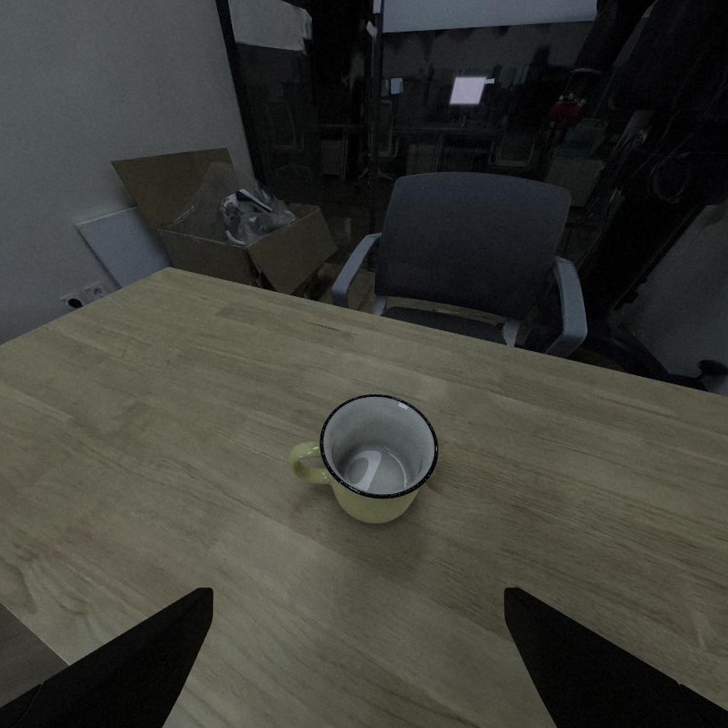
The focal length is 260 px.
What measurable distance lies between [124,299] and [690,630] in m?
0.872

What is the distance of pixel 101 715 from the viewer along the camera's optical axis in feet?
0.131

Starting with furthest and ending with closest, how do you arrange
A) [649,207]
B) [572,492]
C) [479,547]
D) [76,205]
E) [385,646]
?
[76,205]
[649,207]
[572,492]
[479,547]
[385,646]

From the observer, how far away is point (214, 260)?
1.361 metres

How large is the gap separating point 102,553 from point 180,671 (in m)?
0.263

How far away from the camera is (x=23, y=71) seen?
3.268ft

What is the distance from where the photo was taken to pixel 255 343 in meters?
0.437

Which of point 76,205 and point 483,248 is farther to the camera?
point 76,205

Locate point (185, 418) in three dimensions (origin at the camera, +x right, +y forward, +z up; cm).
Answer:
(-22.7, 32.2, -7.1)

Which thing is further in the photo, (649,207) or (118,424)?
(649,207)

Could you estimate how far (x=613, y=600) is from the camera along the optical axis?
20.5 cm

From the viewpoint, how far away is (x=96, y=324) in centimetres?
46.5

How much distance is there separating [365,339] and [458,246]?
0.547 metres

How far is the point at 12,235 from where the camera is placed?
3.349 ft

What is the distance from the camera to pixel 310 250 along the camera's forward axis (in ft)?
5.353

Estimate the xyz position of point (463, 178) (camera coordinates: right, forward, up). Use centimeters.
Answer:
(26.6, 76.9, 49.6)

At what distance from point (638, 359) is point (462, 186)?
40.39 inches
